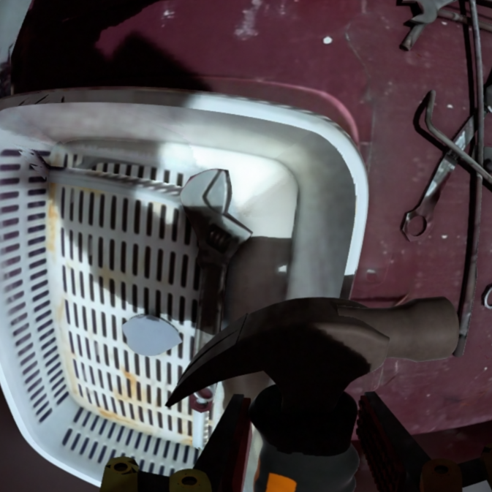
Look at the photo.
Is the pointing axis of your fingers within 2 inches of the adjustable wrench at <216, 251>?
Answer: Nope.
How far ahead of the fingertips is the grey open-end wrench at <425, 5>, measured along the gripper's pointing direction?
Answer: About 1.8 inches.
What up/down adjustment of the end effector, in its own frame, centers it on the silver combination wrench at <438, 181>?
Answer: Up by 4.8 inches.
